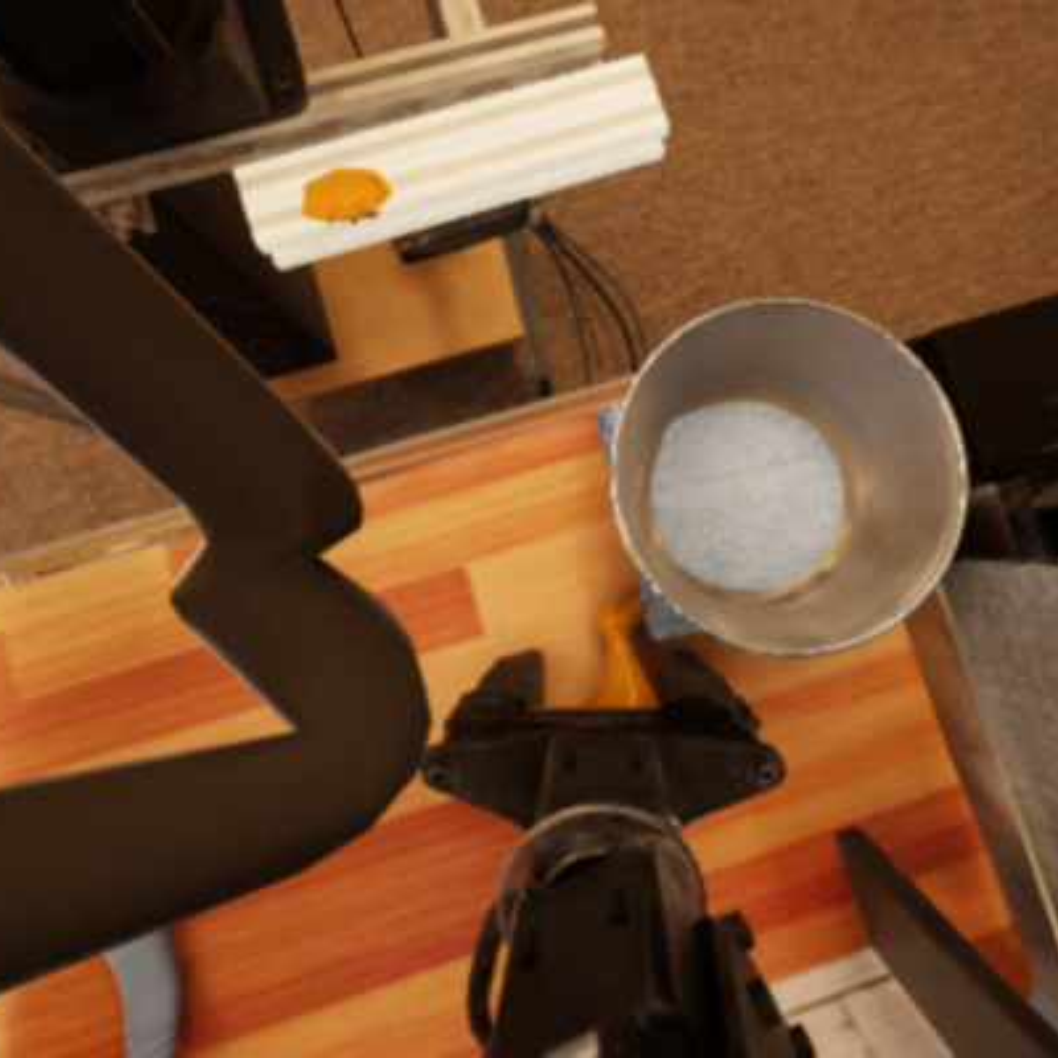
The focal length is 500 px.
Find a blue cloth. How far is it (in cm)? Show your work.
Location: (710, 493)
Edge pixels: (650, 495), (843, 495)
Size in the image = 843 − 650 = 193 px
True size ≈ 7.9 cm
Depth = focal length × true size ÷ size in the image = 500 × 7.9 ÷ 193 = 20.5 cm
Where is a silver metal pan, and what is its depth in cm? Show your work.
Location: (847, 604)
Edge pixels: (658, 349), (917, 608)
Size in the image = √((917 − 658)² + (608 − 349)²) = 366 px
True size ≈ 11.9 cm
Depth = focal length × true size ÷ size in the image = 500 × 11.9 ÷ 366 = 16.3 cm
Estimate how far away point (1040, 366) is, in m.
0.392
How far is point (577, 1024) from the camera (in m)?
0.064
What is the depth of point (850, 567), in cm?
19.2
